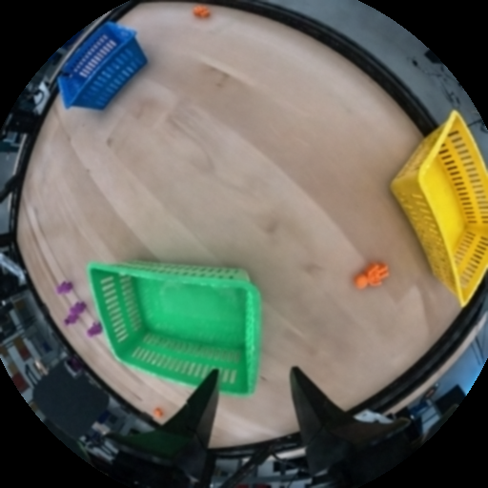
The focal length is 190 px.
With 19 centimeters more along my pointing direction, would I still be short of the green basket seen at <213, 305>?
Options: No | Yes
No
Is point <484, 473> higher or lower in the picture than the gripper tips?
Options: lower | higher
lower
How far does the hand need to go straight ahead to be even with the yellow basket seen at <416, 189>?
1.1 centimeters
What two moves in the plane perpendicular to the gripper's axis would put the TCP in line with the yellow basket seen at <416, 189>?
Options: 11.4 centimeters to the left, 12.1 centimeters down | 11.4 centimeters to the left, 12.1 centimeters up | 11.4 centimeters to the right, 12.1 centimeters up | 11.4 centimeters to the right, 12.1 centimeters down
11.4 centimeters to the right, 12.1 centimeters up
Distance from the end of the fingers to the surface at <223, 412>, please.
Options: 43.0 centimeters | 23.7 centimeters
23.7 centimeters
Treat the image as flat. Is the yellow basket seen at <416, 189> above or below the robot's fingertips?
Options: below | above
above
